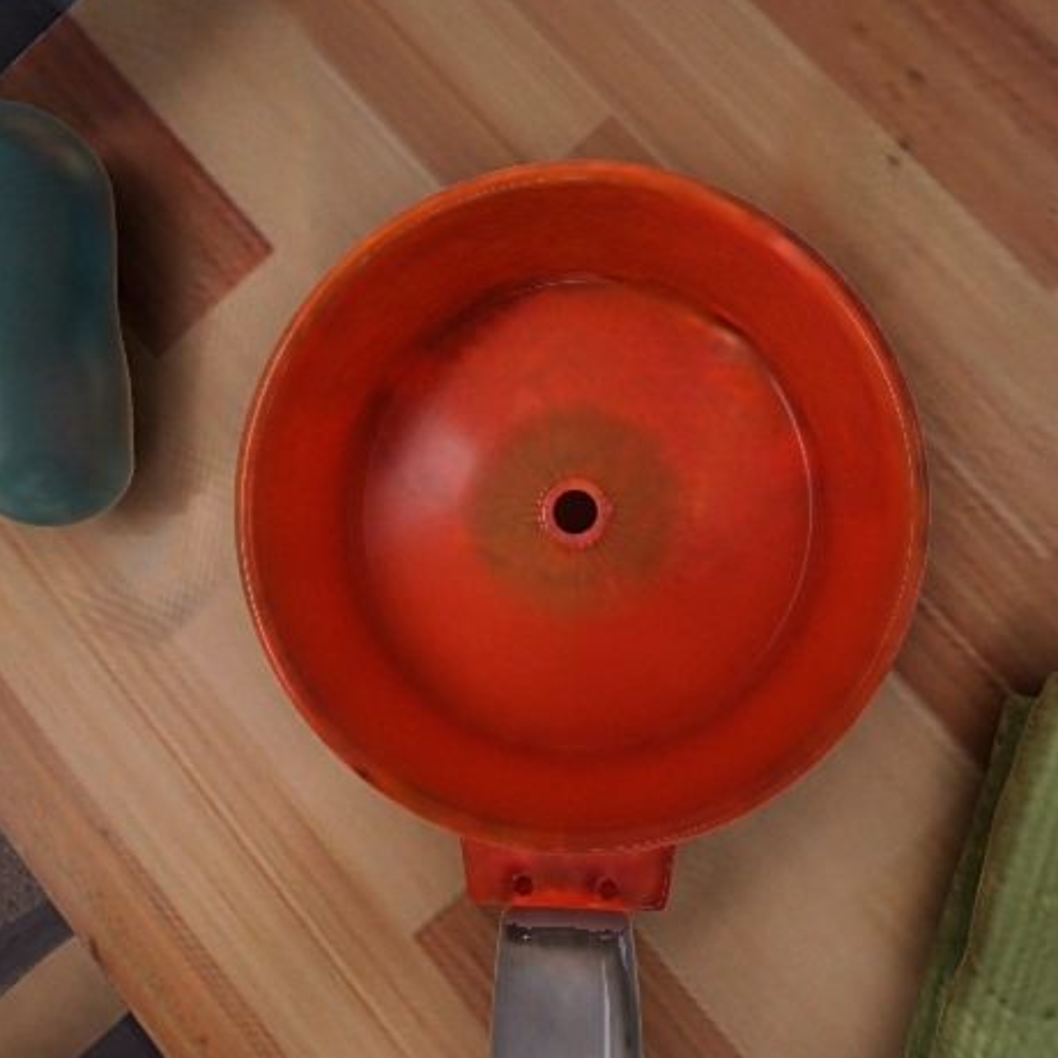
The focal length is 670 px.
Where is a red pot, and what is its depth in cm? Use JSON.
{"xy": [486, 555], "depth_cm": 11.1}
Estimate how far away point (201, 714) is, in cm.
11.8
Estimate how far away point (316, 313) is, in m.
0.09
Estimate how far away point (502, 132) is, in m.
0.12
